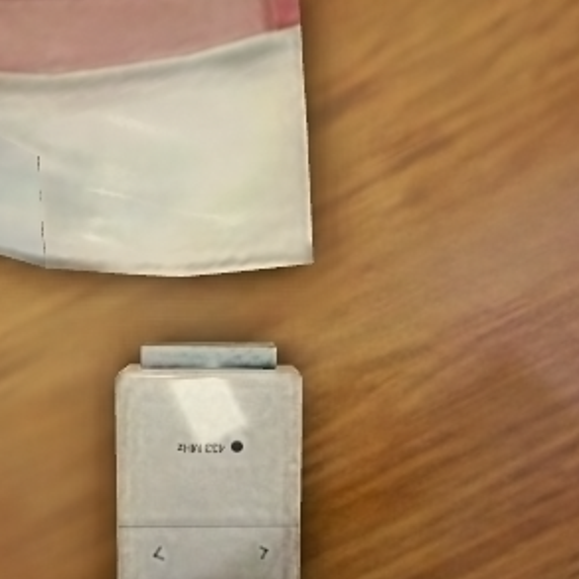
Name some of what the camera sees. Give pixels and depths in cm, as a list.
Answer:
- white remote [222, 556]: 13.0 cm

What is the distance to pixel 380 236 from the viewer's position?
0.148m

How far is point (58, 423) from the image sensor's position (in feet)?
0.458

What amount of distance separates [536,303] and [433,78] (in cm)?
6.4

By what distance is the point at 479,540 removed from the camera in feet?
0.497

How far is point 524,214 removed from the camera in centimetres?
15.2

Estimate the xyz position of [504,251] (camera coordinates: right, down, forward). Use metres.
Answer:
(0.055, -0.009, 0.151)

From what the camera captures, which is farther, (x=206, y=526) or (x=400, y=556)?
(x=400, y=556)

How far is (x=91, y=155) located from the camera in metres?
0.130

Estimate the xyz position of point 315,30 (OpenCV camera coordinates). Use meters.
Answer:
(0.006, -0.064, 0.146)

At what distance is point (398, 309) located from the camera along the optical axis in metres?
0.149

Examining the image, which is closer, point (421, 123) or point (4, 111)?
point (4, 111)

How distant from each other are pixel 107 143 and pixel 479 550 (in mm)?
142

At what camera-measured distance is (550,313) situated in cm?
15.3

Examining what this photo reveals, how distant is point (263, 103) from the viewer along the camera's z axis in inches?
5.31

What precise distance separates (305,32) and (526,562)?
151 mm

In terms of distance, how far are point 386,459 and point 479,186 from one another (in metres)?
0.075
